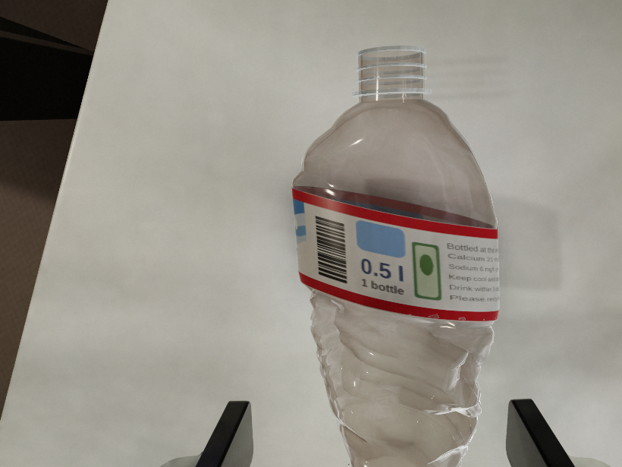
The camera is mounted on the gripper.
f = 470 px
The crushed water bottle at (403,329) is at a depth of 17.7 cm.
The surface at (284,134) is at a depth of 21.1 cm.
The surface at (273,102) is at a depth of 20.9 cm.
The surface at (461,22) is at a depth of 19.1 cm.
